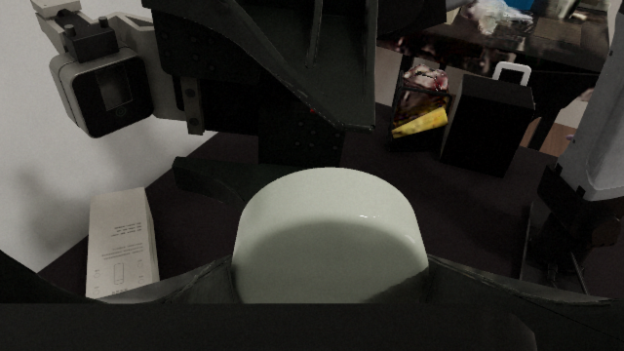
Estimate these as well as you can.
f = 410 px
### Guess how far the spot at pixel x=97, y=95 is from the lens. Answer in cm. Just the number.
21.5

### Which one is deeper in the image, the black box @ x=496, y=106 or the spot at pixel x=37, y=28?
black box @ x=496, y=106

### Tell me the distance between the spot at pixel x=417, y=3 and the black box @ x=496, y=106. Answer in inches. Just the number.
17.3

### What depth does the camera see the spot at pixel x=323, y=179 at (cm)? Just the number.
11.6

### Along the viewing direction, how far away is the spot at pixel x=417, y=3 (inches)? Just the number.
10.0

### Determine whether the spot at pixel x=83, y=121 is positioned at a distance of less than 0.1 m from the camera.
No.

